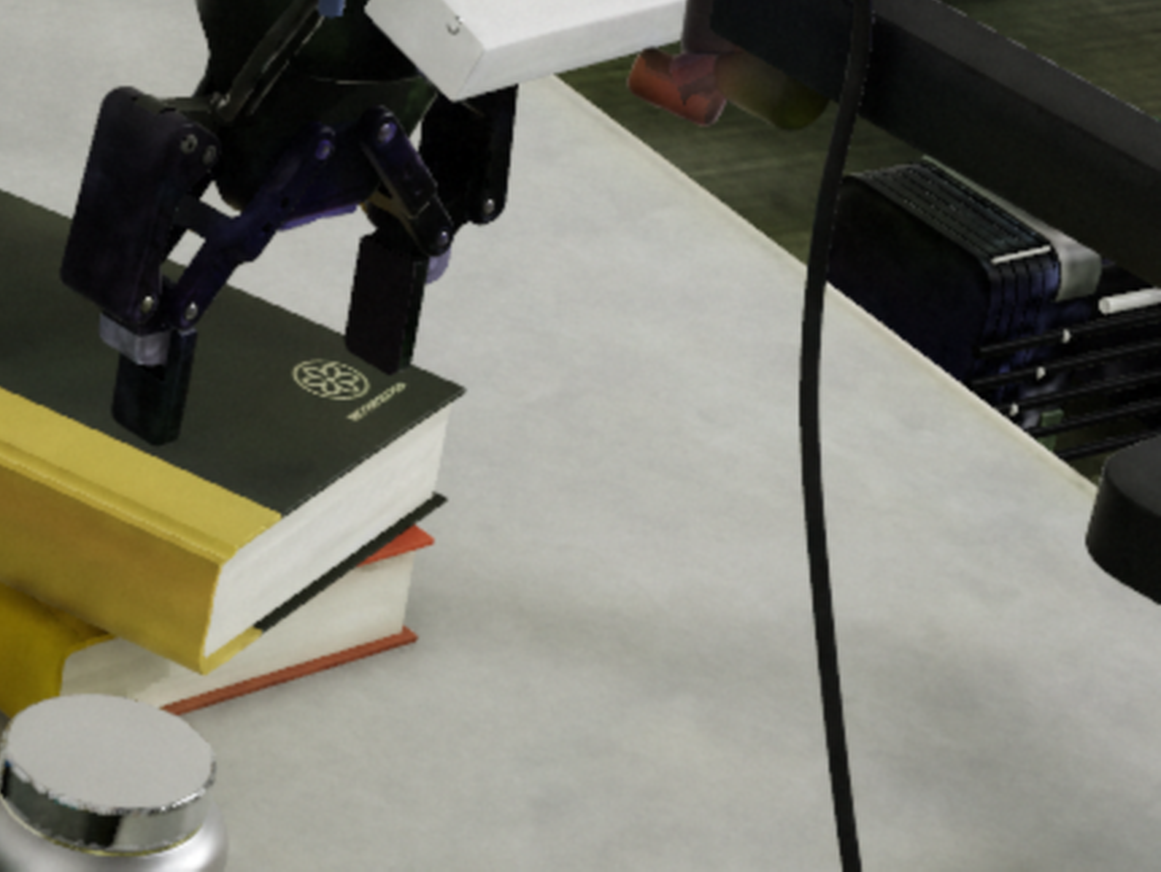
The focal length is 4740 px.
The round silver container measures 0.06 m across.
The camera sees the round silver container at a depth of 1.37 m.
